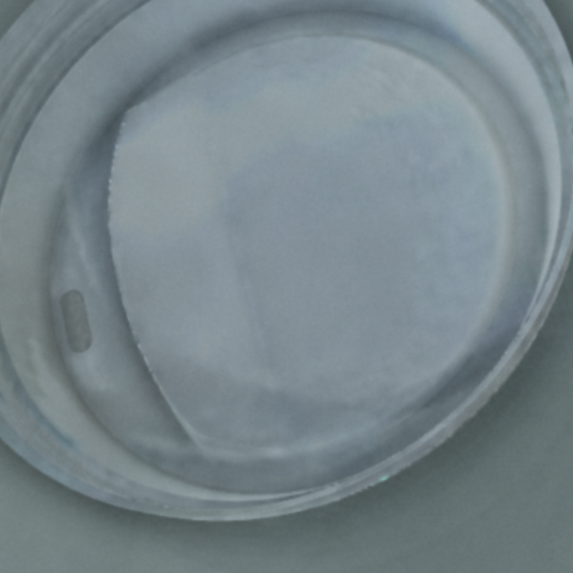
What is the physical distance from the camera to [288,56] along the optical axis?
0.330 metres

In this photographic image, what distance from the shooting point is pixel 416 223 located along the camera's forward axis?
312 millimetres

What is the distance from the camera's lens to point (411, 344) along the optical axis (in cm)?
30.5

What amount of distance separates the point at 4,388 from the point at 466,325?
0.064 m

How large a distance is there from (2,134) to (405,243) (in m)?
0.062

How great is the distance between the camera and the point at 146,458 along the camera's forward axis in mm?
314

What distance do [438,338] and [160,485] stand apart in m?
0.042

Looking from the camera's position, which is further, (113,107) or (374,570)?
(113,107)

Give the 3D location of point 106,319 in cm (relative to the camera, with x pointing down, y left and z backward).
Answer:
(0.5, 2.6, -32.5)

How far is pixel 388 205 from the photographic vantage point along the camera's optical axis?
0.315 m

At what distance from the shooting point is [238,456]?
0.307 m

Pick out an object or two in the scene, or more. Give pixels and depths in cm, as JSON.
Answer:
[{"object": "white plastic lid", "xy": [369, 218], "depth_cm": 31.5}]

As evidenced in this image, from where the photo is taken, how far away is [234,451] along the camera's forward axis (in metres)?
0.306

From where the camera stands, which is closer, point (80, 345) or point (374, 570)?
point (374, 570)

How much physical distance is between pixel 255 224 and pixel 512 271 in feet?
0.125

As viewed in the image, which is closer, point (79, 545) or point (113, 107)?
point (79, 545)

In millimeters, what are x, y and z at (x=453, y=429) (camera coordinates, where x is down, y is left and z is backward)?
(18, -21, -284)

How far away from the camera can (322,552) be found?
0.301 meters
